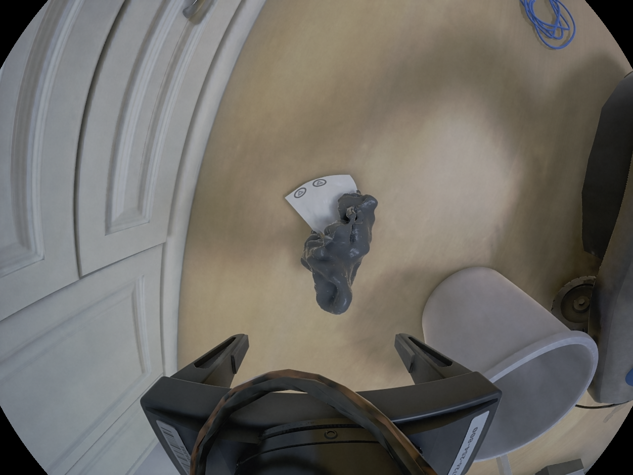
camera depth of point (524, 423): 0.19m
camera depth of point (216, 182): 0.42m
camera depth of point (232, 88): 0.37m
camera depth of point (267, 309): 0.47m
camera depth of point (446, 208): 0.35m
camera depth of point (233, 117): 0.38m
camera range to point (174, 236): 0.43m
